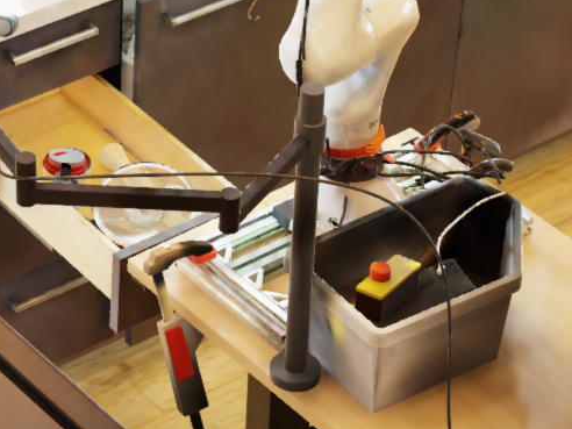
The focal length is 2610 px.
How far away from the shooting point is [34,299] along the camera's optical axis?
15.351 feet

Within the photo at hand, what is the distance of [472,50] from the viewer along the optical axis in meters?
5.18

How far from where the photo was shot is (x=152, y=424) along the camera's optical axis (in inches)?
192.41

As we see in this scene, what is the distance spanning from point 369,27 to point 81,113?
2.938 feet

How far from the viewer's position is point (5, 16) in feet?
11.54

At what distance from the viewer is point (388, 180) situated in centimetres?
404.5

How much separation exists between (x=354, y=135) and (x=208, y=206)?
0.58 metres

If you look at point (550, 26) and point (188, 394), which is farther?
point (550, 26)

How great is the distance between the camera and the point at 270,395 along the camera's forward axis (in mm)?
4408

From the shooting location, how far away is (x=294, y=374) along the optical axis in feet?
12.63

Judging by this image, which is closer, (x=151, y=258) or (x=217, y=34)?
(x=151, y=258)

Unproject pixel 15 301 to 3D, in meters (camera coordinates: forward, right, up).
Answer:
(4.670, -0.484, -0.156)

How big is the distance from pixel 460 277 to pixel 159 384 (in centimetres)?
122.6

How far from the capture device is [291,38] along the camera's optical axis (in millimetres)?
3845

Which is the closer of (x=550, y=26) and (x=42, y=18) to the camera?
(x=42, y=18)

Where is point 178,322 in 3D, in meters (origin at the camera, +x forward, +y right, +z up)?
(4.015, -0.165, -0.166)

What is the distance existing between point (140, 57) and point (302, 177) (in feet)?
3.55
